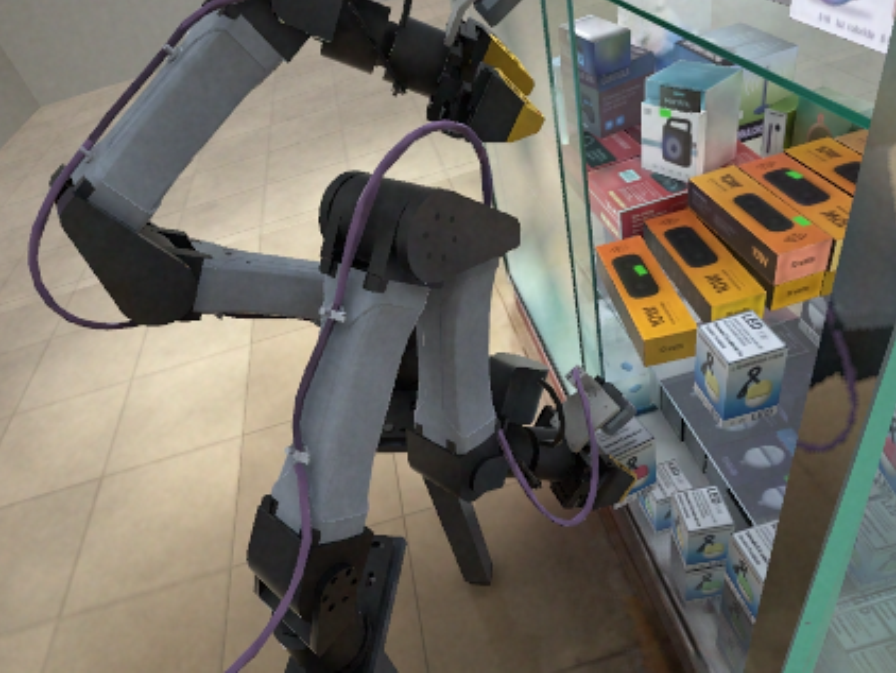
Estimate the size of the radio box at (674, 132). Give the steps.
True span: about 12.8 cm
Opposite edges: (674, 87), (674, 178)
Apparent span = 178 - 87 = 91 px
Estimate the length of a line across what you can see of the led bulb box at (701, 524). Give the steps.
True span: about 10.7 cm
Opposite edges: (695, 488), (709, 566)
Apparent span = sqrt((709 - 695)^2 + (566 - 488)^2) = 79 px
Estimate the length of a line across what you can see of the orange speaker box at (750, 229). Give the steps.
True span: about 7.8 cm
Opposite edges: (734, 248), (778, 199)
Apparent span = sqrt((778 - 734)^2 + (248 - 199)^2) = 66 px
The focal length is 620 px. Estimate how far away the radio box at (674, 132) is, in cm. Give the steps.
Depth = focal length * true span / apparent span = 620 * 12.8 / 91 = 87.2 cm
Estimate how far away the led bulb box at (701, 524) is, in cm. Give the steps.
Depth = focal length * true span / apparent span = 620 * 10.7 / 79 = 84.0 cm
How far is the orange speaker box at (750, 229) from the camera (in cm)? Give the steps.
Depth = focal length * true span / apparent span = 620 * 7.8 / 66 = 73.3 cm
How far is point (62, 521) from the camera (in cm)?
141.4
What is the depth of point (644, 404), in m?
1.16
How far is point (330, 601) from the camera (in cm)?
44.9
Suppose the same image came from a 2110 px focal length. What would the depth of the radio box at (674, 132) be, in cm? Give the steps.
Depth = focal length * true span / apparent span = 2110 * 12.8 / 91 = 296.8 cm
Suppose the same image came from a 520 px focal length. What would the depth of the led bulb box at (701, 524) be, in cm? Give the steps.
Depth = focal length * true span / apparent span = 520 * 10.7 / 79 = 70.4 cm
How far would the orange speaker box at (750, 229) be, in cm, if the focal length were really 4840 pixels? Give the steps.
Depth = focal length * true span / apparent span = 4840 * 7.8 / 66 = 572.0 cm
